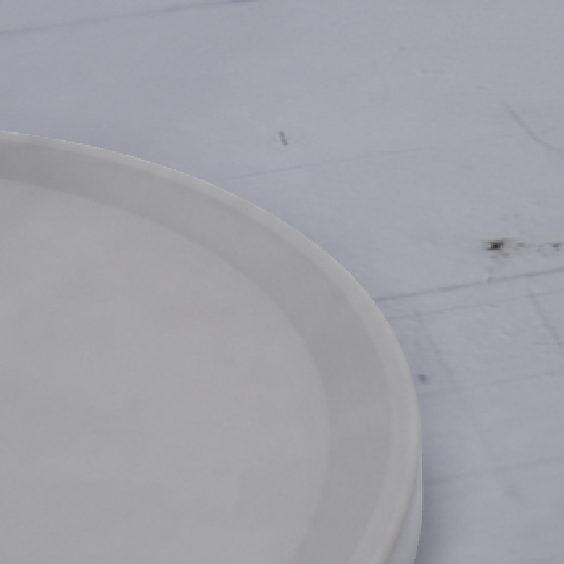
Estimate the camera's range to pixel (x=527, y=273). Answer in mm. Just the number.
457
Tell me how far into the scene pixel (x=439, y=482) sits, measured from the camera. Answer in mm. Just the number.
404
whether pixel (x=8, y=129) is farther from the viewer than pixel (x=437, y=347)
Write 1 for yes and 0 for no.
1
